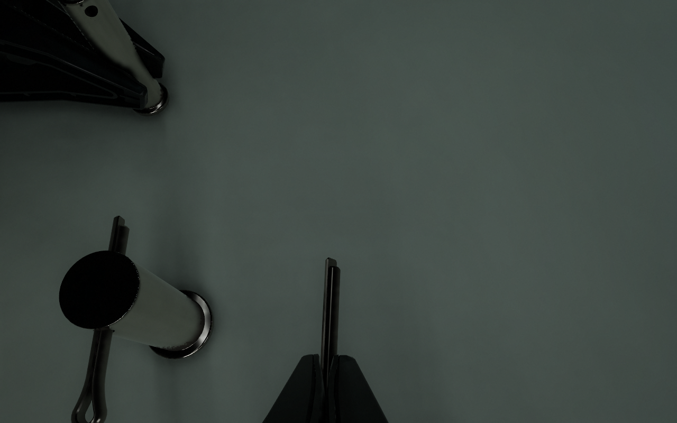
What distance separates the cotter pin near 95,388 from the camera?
approx. 111 millimetres

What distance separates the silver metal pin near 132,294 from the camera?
approx. 115 millimetres

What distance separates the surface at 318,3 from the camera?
approx. 234 millimetres

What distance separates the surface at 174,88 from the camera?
approx. 215 millimetres

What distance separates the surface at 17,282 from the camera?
approx. 182 millimetres

